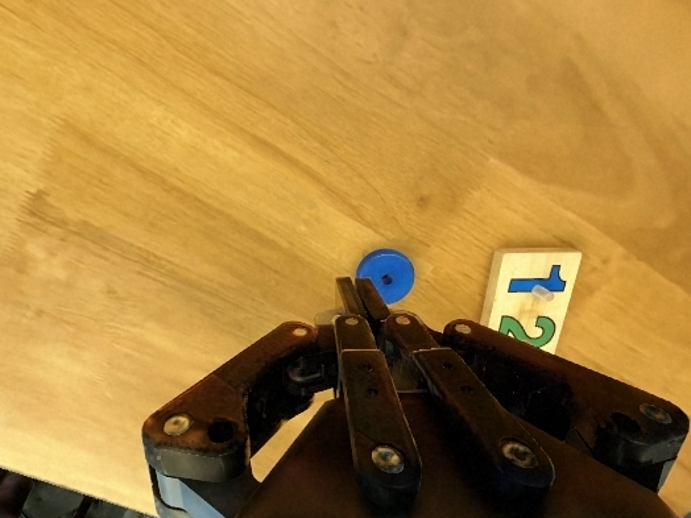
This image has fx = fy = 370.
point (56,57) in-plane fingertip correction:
left by 5.8 in / up by 4.2 in
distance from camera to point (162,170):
8.6 in
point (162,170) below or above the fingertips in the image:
above
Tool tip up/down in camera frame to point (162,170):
up
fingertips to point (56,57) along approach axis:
2.9 in
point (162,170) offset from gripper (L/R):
left by 4.0 in
